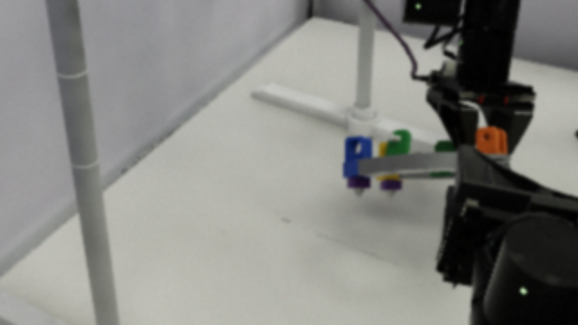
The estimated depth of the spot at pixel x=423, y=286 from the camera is 78.0cm.
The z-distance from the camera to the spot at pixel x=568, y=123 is 105.3cm.
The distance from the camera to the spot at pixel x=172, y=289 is 77.2cm.
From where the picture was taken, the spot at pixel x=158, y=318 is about 73.8cm away.
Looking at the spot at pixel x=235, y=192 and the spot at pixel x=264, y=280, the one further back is the spot at pixel x=235, y=192.
